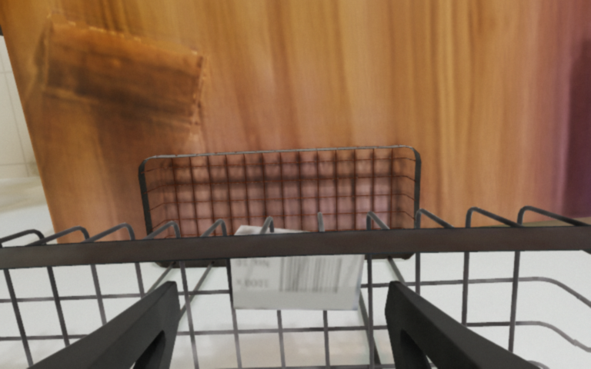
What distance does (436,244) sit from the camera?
0.10m

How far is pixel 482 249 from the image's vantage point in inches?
3.63

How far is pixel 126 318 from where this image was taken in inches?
3.23

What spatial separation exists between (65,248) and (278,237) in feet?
0.22

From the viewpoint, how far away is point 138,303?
0.09 metres

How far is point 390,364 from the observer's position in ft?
0.54

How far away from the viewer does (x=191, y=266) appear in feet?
1.26

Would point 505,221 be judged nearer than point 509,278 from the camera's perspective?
Yes

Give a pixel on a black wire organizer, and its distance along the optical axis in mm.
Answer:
(375, 243), 98 mm

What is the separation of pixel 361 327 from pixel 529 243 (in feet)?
0.29

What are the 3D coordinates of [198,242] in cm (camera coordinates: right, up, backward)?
(-2.9, -1.8, -10.6)

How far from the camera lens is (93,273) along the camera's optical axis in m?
0.16

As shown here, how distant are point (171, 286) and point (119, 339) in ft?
0.10

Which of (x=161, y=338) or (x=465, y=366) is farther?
(x=161, y=338)

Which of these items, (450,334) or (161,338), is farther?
(161,338)

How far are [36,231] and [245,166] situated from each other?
0.26 m

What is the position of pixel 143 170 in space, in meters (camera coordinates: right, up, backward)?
(-0.163, 0.015, -0.374)

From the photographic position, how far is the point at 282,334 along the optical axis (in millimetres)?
162
